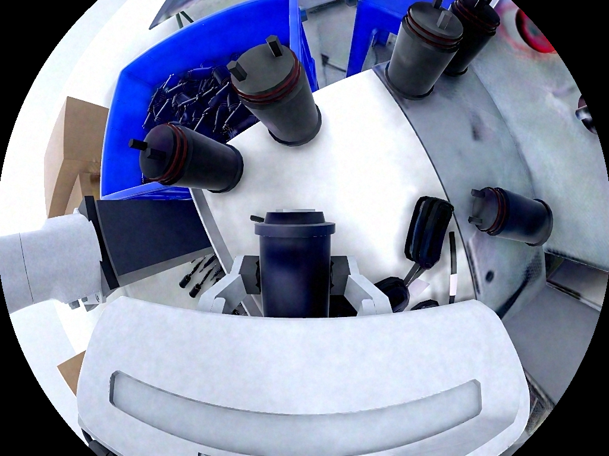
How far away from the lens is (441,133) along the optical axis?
5.78 inches

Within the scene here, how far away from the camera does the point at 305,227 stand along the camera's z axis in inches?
3.87

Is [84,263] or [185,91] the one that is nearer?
[84,263]

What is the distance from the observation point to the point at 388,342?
0.217 ft

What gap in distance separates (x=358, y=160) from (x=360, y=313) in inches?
4.74

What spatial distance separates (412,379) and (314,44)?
1228mm

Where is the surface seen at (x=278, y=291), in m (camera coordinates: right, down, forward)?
(-0.014, 0.033, 0.104)

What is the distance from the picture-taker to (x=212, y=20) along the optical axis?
0.996 feet

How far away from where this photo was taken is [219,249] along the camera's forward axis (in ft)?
0.609

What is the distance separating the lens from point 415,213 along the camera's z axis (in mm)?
156

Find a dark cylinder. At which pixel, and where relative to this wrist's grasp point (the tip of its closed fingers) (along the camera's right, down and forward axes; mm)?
(300,261), offset (4, -5, -26)

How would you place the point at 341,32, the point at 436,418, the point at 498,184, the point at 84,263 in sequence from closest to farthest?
the point at 436,418 → the point at 498,184 → the point at 84,263 → the point at 341,32

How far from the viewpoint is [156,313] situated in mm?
73

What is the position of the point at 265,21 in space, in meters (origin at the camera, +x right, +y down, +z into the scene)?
(-0.097, -0.517, 0.345)

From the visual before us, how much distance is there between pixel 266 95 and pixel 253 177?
99 mm

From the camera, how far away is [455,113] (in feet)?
0.463

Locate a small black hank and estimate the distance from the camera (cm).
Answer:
(438,213), 13.0 cm

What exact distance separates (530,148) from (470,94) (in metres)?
0.081

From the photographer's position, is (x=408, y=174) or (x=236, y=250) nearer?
(x=408, y=174)
